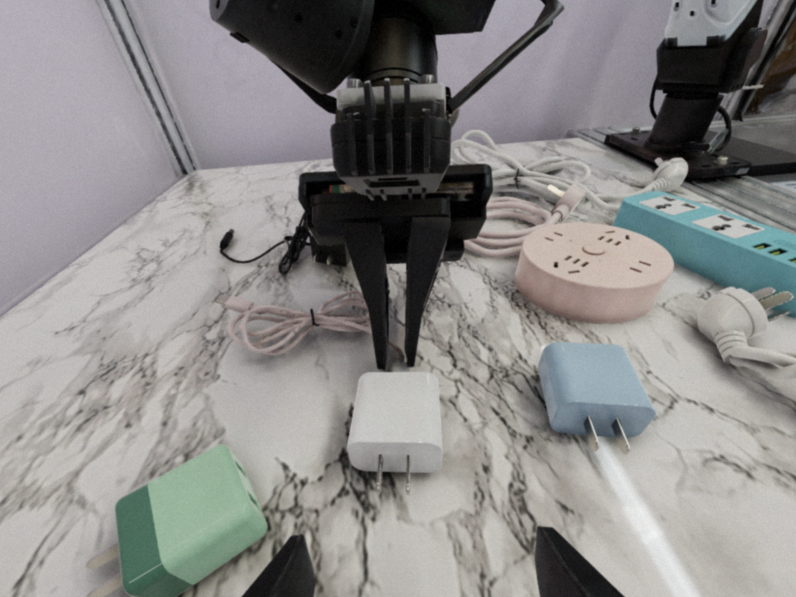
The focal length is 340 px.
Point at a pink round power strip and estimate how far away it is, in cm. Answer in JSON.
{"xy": [551, 267], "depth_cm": 23.8}
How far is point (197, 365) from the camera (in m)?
0.231
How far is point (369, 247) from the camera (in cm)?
17.0
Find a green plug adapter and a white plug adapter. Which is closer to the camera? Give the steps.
Green plug adapter: pixel (212, 512), depth ≈ 13.0 cm
White plug adapter: pixel (386, 427), depth ≈ 15.0 cm
Comparison: 13.0 < 15.0
Closer to the camera: green plug adapter
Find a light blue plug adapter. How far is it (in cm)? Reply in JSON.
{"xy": [576, 378], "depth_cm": 16.6}
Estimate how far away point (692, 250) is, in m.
0.268
